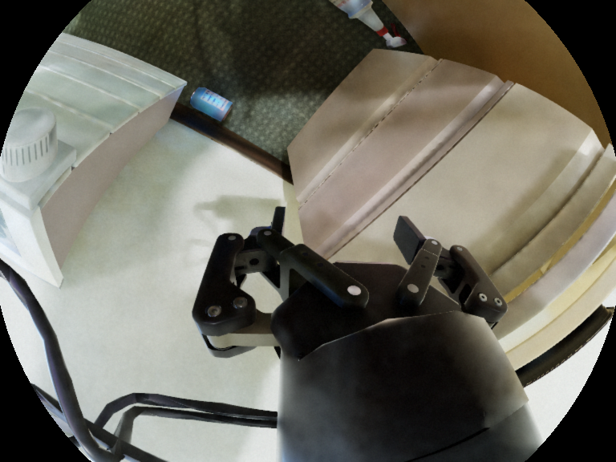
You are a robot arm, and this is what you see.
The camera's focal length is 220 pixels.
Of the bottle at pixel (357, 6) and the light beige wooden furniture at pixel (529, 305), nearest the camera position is the light beige wooden furniture.
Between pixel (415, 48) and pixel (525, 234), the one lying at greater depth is pixel (415, 48).
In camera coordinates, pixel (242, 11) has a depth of thirty-five centimetres.
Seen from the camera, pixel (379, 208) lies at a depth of twenty-six centimetres.
